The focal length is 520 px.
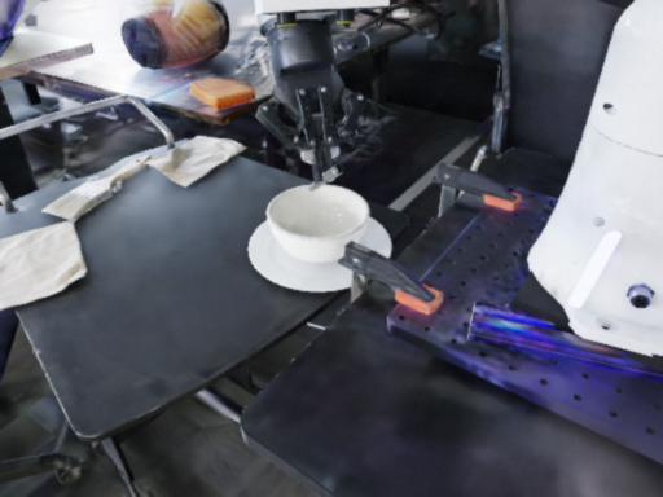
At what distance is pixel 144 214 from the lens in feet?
2.55

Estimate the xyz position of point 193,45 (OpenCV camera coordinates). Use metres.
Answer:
(-0.452, -0.665, 1.699)

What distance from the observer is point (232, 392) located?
4.554ft

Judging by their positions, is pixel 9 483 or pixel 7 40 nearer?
pixel 9 483

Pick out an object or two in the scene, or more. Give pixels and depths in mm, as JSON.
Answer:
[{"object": "white bowl", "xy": [330, 206], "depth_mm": 721}, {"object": "wrinkled off-white sheet", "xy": [44, 255], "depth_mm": 691}, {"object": "orange block", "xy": [242, 89], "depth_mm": 1517}, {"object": "paintbrush", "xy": [101, 189], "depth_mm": 809}]

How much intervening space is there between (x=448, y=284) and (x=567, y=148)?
43.84 inches

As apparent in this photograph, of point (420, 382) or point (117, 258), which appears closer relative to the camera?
point (420, 382)

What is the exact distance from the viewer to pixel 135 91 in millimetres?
1604

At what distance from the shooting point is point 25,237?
71.9cm

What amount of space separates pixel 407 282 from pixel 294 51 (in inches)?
11.18

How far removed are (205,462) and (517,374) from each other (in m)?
1.01

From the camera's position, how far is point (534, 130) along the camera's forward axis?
4.849ft

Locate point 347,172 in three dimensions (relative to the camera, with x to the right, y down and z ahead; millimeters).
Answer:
(74, -348, 2377)

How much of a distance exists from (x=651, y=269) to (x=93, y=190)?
747 millimetres

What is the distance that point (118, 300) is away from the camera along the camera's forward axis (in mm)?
623

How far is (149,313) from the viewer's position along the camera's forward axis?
0.60 m

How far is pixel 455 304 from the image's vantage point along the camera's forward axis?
18.97 inches

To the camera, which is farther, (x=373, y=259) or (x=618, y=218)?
(x=373, y=259)
